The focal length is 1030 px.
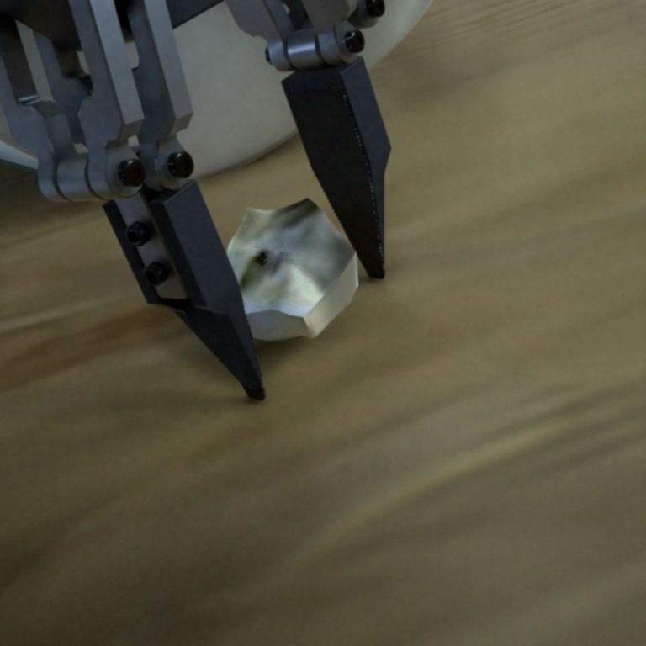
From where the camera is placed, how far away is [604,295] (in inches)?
10.31

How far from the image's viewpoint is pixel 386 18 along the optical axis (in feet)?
1.194

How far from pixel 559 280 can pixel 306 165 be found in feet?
0.412

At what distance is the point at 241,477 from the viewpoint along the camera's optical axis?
0.233 metres

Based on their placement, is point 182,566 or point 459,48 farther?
point 459,48

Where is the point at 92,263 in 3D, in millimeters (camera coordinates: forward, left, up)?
(338, 75, 19)

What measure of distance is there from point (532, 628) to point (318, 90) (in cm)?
14.6

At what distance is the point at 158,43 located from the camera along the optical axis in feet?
0.663

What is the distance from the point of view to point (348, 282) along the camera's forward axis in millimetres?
256

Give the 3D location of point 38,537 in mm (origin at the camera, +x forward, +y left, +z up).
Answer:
(230, 63, -48)

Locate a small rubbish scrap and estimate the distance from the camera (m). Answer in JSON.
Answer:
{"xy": [317, 276], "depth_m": 0.253}

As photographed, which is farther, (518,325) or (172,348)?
(172,348)

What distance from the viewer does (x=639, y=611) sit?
0.180 m

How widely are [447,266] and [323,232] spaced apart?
47 mm

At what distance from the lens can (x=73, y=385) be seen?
279 millimetres

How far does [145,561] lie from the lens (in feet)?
0.711

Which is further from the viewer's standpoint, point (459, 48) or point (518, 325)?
point (459, 48)

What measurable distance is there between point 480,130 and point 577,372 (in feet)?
0.475
